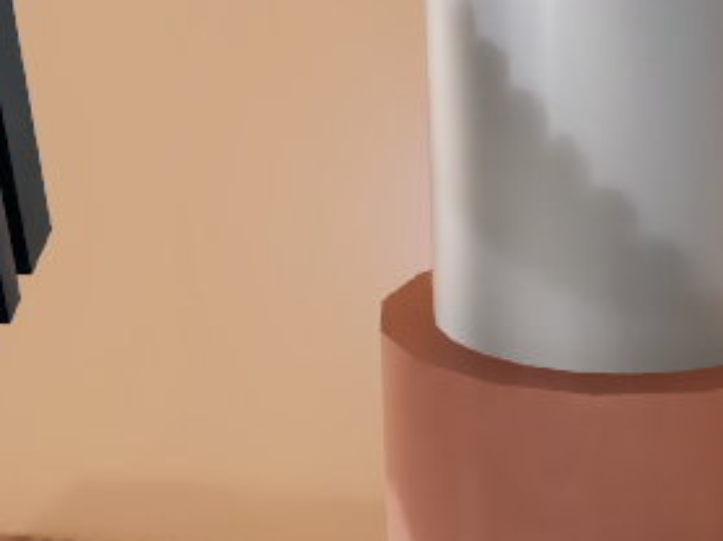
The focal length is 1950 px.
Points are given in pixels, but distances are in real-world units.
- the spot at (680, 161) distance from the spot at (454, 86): 0.013 meters.
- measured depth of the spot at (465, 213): 0.102 meters.
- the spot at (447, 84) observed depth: 0.102 meters.
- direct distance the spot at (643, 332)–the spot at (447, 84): 0.017 meters.
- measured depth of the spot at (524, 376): 0.100 meters.
